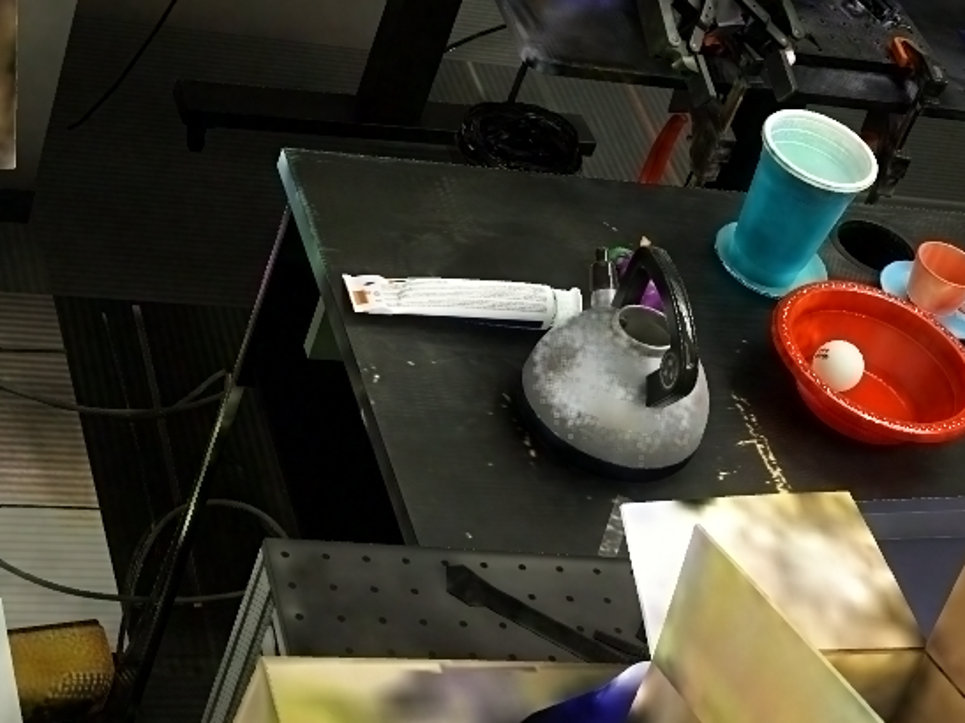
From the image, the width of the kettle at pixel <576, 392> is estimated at 0.12 meters.
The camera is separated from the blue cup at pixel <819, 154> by 1.95 meters.
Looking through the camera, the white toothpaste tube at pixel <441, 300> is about 1.76 meters away.
